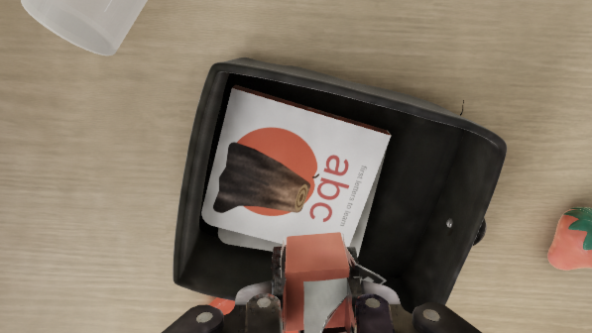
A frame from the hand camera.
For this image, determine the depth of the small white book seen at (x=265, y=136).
8.9 inches
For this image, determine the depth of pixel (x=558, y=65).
9.8 inches
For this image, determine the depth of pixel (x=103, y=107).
10.1 inches
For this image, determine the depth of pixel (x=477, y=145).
8.9 inches
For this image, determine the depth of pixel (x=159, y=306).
12.0 inches
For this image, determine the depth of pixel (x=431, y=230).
10.5 inches
